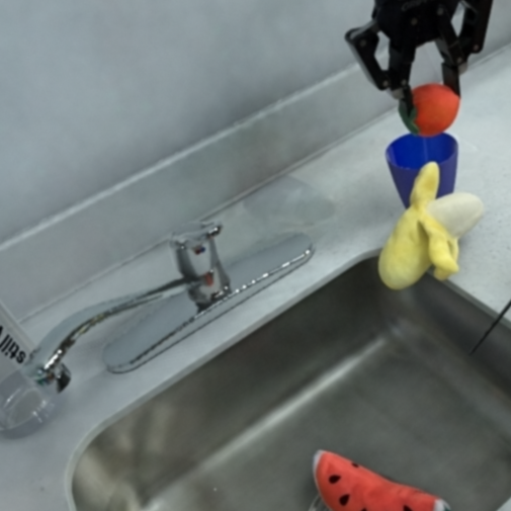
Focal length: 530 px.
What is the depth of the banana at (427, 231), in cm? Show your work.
Actual span: about 6.1 cm
Opposite edges: (399, 219), (457, 245)
Span in pixels = sqrt((457 - 399)^2 + (245 - 219)^2) = 64 px
Depth = focal length * actual span / span in pixels = 530 * 6.1 / 64 = 50.5 cm
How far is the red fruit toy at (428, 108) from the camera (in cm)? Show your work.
Actual span: about 5.6 cm
Opposite edges: (408, 129), (450, 88)
Span in pixels = sqrt((450 - 408)^2 + (129 - 88)^2) = 59 px
Depth = focal length * actual span / span in pixels = 530 * 5.6 / 59 = 50.3 cm
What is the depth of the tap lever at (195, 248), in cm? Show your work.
Actual span: about 5.5 cm
Opposite edges: (195, 221), (195, 276)
Span in pixels = 276 - 221 = 55 px
Depth = focal length * actual span / span in pixels = 530 * 5.5 / 55 = 53.0 cm
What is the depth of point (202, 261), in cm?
51.6
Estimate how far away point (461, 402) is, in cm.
57.5
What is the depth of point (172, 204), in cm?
68.2
